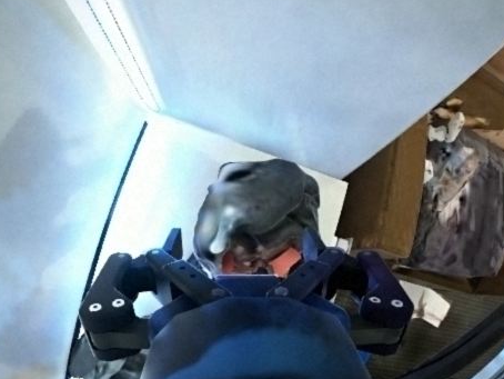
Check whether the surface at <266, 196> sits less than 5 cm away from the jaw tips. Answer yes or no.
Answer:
No.
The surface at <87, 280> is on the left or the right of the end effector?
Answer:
The answer is left.
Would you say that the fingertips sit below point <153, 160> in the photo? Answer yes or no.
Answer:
Yes.
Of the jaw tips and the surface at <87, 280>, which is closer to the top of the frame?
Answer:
The jaw tips are nearer the top of the frame than the surface at <87, 280>.
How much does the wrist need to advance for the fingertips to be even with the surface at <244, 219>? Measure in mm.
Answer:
49 mm in the pointing direction.
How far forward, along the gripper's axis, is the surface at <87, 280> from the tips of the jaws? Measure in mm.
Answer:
Approx. 204 mm.
